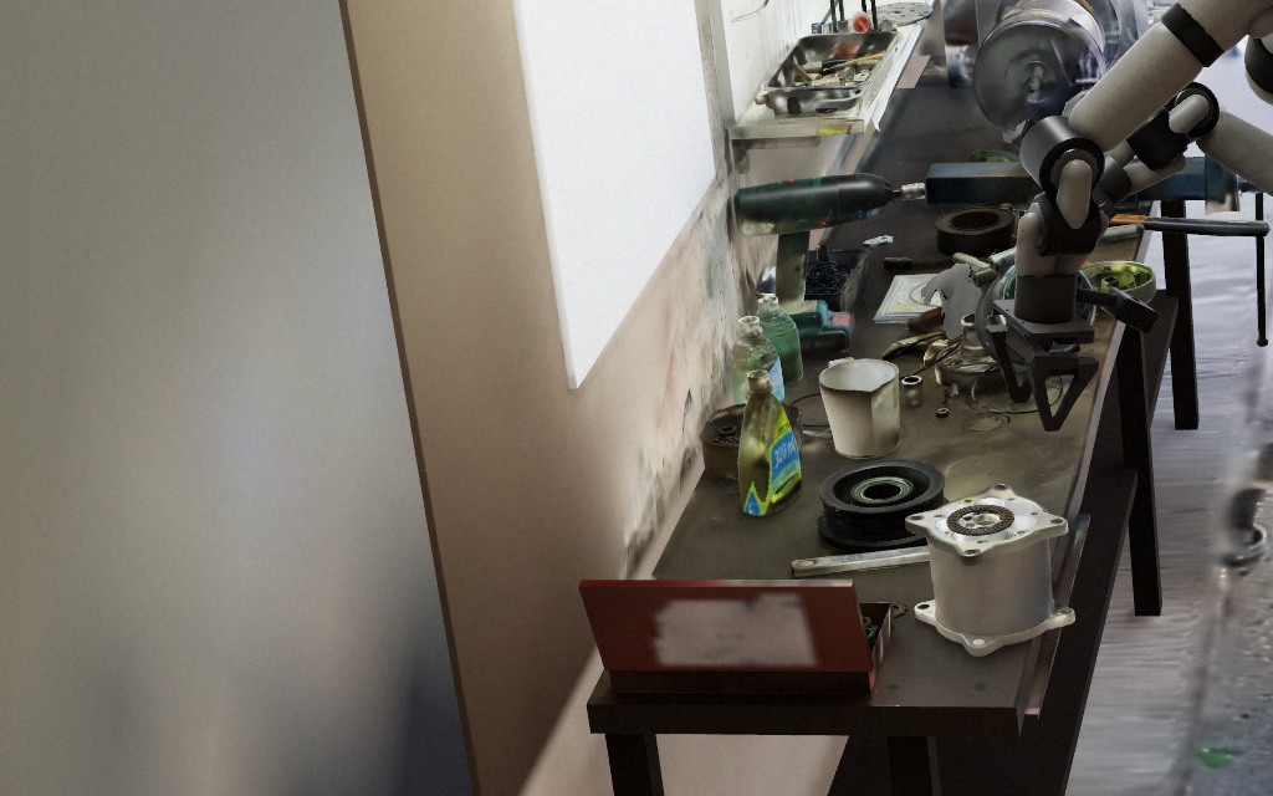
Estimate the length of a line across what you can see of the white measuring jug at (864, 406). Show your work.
Physical size: about 8.1 cm
Opposite edges: (825, 408), (898, 406)
Size in pixels = sqrt((898 - 825)^2 + (408 - 406)^2) = 73 px
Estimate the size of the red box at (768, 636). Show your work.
Physical size: about 29.1 cm
Opposite edges: (594, 636), (892, 636)
Size in pixels = 892 - 594 = 298 px
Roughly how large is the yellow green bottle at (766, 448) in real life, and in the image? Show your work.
Physical size: about 15.5 cm
Opposite edges: (758, 370), (774, 513)
Size in pixels = sqrt((774 - 758)^2 + (513 - 370)^2) = 144 px
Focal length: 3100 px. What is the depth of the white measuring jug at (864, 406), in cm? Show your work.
Depth = focal length * physical size / size in pixels = 3100 * 8.1 / 73 = 344.0 cm
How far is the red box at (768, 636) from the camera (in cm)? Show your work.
Depth = focal length * physical size / size in pixels = 3100 * 29.1 / 298 = 302.7 cm
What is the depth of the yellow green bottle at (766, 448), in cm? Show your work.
Depth = focal length * physical size / size in pixels = 3100 * 15.5 / 144 = 333.7 cm
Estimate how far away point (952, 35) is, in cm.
462.5
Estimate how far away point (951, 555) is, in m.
2.977
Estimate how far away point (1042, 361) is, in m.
2.858
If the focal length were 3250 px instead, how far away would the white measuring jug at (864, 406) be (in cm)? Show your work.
Depth = focal length * physical size / size in pixels = 3250 * 8.1 / 73 = 360.6 cm
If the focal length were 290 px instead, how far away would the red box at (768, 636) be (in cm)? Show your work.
Depth = focal length * physical size / size in pixels = 290 * 29.1 / 298 = 28.3 cm
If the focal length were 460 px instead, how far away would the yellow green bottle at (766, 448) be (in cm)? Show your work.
Depth = focal length * physical size / size in pixels = 460 * 15.5 / 144 = 49.5 cm
